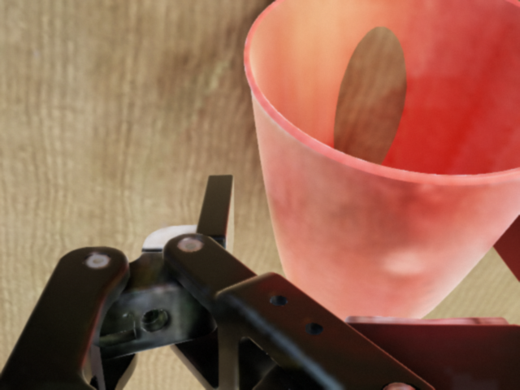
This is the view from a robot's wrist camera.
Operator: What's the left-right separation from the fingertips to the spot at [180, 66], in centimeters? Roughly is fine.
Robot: It's 6cm left.
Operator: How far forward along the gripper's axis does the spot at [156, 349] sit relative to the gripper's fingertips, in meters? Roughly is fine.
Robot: 0.04m in the pointing direction.
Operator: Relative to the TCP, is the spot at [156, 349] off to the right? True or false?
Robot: false
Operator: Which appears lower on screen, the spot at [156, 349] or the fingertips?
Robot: In the picture, the spot at [156, 349] appears lower than the fingertips.
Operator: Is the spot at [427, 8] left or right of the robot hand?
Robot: Right for the spot at [427, 8].
